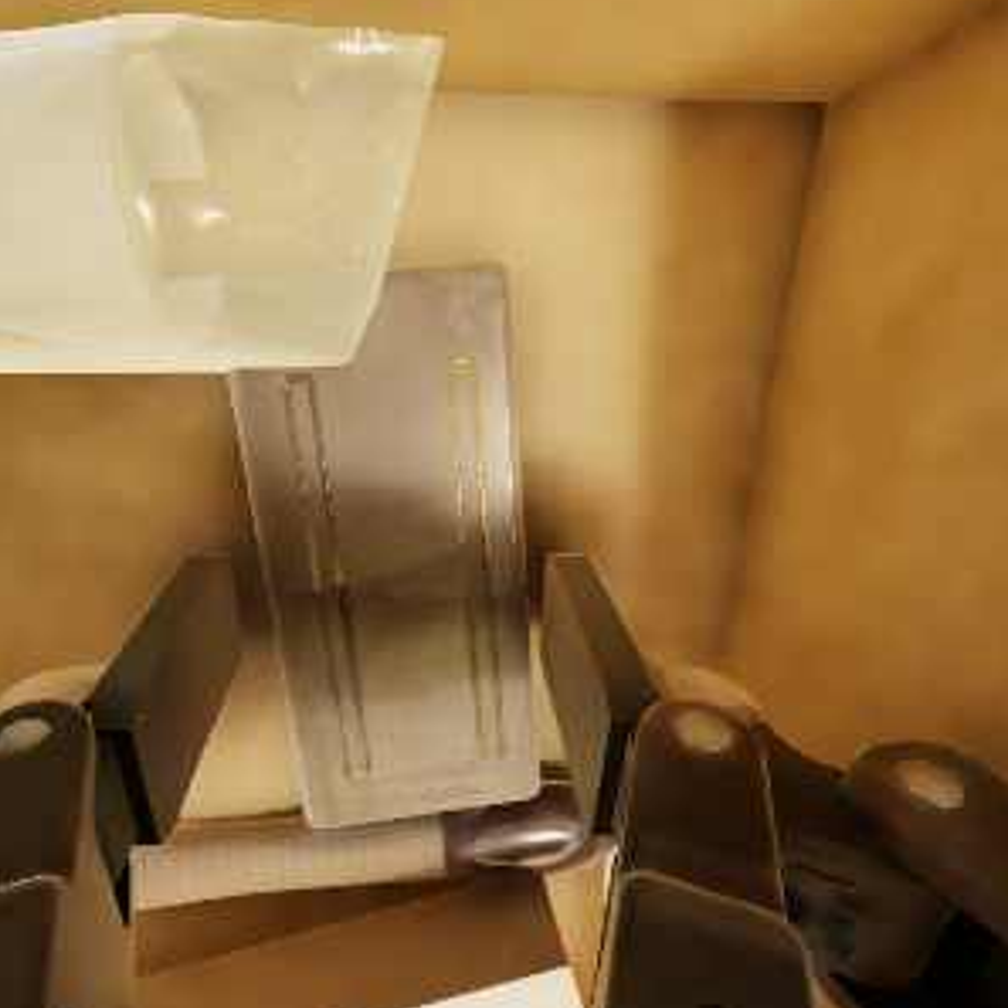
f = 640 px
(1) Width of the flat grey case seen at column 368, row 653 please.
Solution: approx. 4.2 centimeters
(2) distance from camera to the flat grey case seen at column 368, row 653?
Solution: approx. 10.7 centimeters
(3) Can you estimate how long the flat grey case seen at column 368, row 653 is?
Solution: approx. 8.6 centimeters
